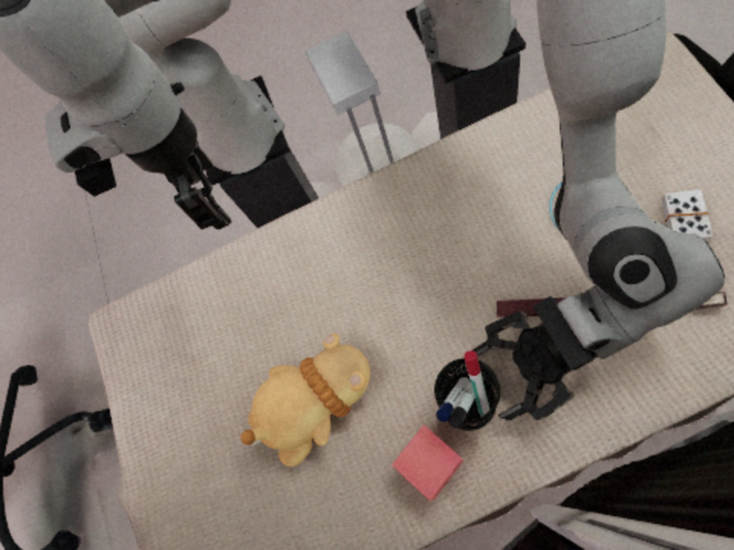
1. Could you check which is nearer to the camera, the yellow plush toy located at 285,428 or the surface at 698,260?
the surface at 698,260
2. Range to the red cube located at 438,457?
737 mm
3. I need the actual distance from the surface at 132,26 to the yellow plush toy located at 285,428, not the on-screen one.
599 mm
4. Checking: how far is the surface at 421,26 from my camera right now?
1093 mm
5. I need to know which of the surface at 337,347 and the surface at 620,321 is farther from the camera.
the surface at 337,347
